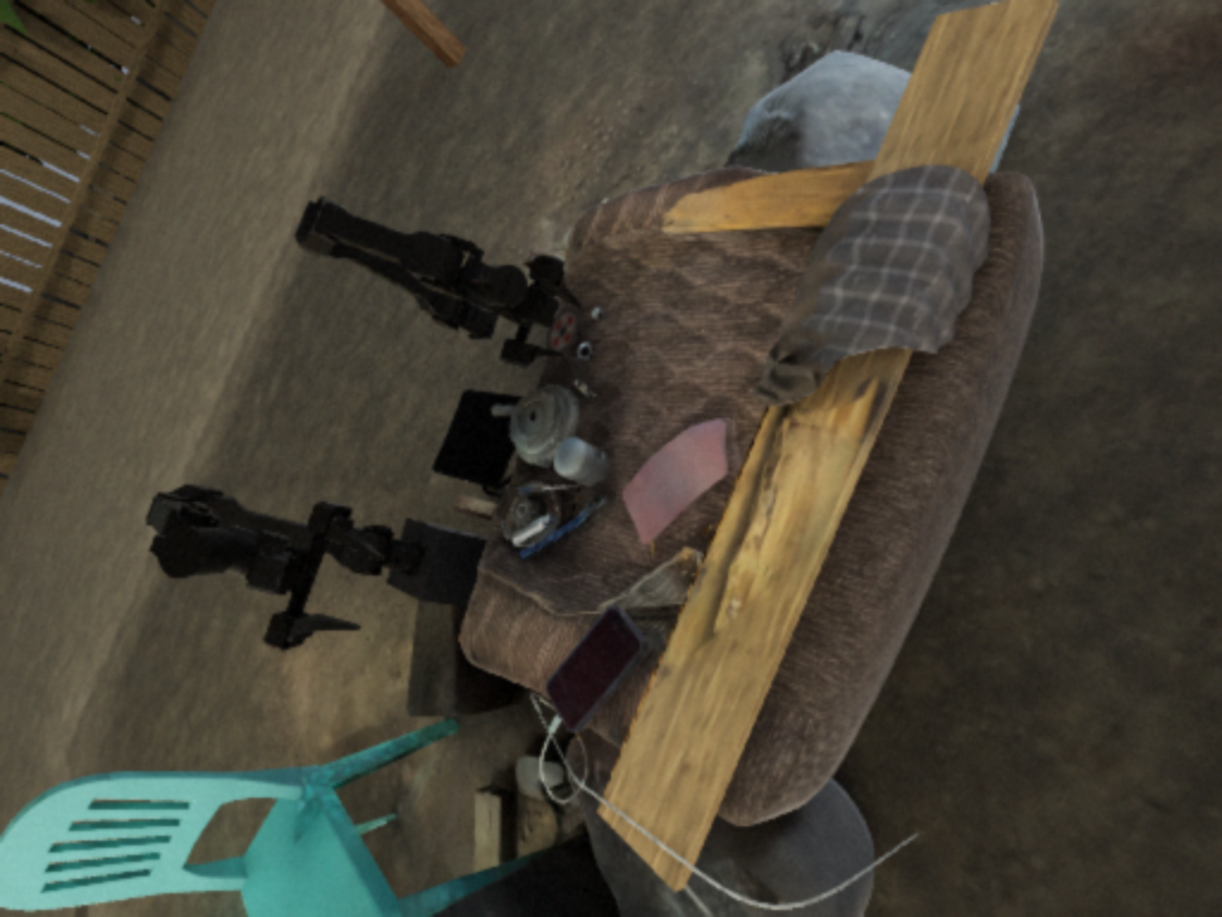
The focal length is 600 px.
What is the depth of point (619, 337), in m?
1.009
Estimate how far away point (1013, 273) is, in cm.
66.3
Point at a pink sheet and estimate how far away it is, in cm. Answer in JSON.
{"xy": [700, 457], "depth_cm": 83.0}
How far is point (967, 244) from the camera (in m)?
0.609
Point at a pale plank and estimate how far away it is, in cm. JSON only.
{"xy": [700, 698], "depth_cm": 64.4}
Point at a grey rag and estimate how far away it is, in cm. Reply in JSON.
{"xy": [905, 225], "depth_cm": 62.4}
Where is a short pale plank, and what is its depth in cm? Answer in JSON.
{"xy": [798, 216], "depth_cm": 76.6}
